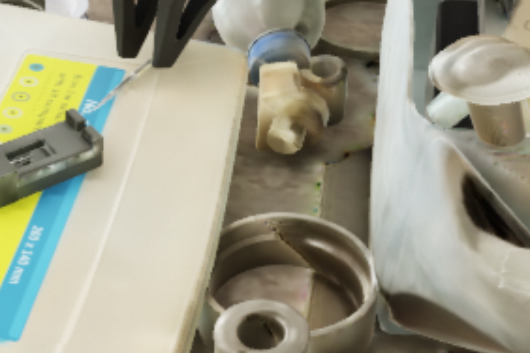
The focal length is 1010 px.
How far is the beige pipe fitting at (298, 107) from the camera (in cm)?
50.5
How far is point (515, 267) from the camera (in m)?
0.320
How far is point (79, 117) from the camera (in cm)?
43.2
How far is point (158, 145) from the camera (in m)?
0.449
